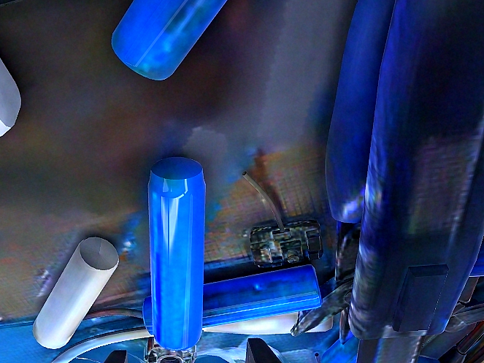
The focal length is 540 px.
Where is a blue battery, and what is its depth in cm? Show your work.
Pixel: (182, 233)
Edge pixels: (150, 253), (203, 253)
Span in the image = 203 − 150 = 53 px
Physical span ≈ 1.3 cm
Distance from the camera = focal length × physical span / span in the image = 540 × 1.3 / 53 = 13.2 cm
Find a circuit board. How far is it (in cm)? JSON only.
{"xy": [280, 251], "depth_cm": 15.5}
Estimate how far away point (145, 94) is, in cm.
12.3
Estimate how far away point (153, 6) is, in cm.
9.7
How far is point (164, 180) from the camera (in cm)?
12.4
